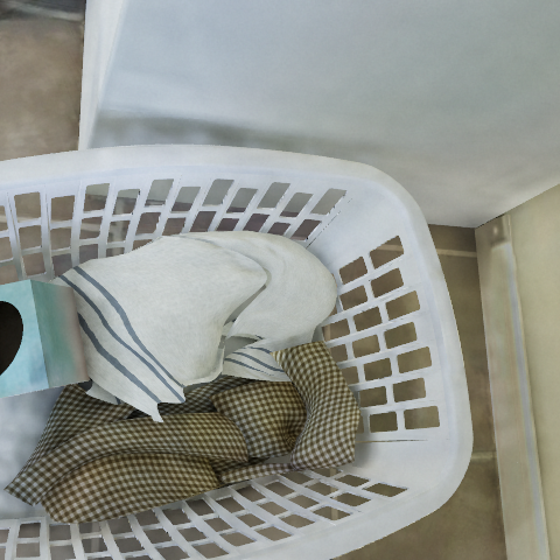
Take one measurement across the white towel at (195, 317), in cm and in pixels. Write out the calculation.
Physical size ≈ 31.8 cm
Endpoints: (84, 353), (331, 274)
Size in the image = √((331 − 84)² + (353 − 274)²) = 259 px
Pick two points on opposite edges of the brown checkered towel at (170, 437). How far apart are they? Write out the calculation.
Physical size ≈ 38.9 cm
Endpoints: (25, 463), (358, 405)
Size in the image = √((358 − 25)² + (463 − 405)²) = 338 px
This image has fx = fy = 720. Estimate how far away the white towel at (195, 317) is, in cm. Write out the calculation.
Distance from the camera = focal length × physical size ÷ size in the image = 720 × 31.8 ÷ 259 = 88.4 cm
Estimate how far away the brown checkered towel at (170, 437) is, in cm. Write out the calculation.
Distance from the camera = focal length × physical size ÷ size in the image = 720 × 38.9 ÷ 338 = 82.9 cm
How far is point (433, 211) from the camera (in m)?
1.079
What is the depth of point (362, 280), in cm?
90.2
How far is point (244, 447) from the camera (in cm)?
89.5
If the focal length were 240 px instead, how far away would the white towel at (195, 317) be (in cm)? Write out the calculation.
Distance from the camera = focal length × physical size ÷ size in the image = 240 × 31.8 ÷ 259 = 29.5 cm
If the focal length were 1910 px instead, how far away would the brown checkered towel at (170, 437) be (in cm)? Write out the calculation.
Distance from the camera = focal length × physical size ÷ size in the image = 1910 × 38.9 ÷ 338 = 219.8 cm
